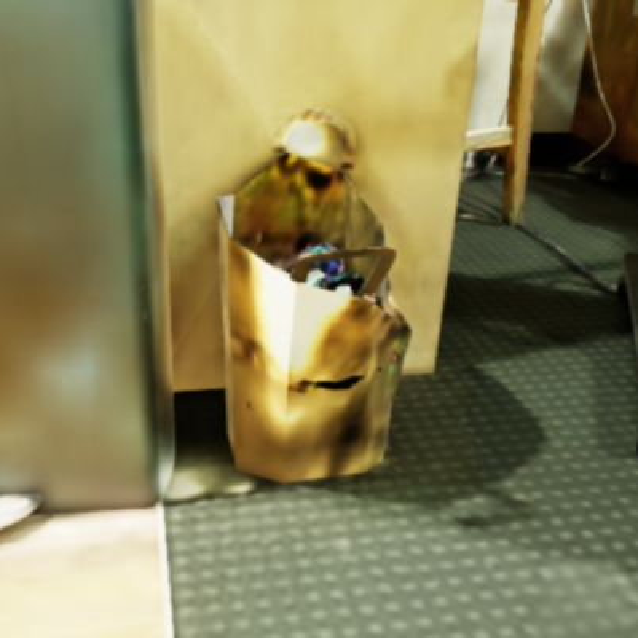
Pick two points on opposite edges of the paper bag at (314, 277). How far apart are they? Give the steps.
Physical size ≈ 49.4 cm
Edges: (306, 110), (324, 478)
Size in the image = sqrt((324 - 306)^2 + (478 - 110)^2) = 368 px
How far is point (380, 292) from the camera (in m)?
1.13
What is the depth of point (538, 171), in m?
2.41
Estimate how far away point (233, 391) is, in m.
1.00
